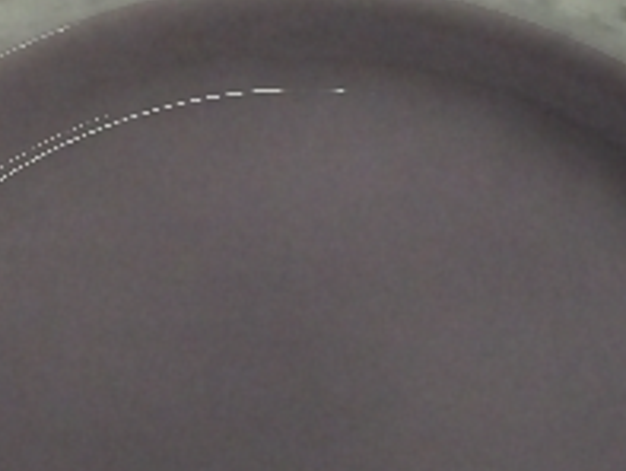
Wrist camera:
Quick one: depth of the point at x=81, y=214?
Its depth is about 8.6 centimeters.
Could you estimate how far the point at x=52, y=332 is from the camera?
It's roughly 8.5 centimeters from the lens.
In this picture, how far from the camera is the point at x=564, y=434?
8.5 centimeters, roughly.
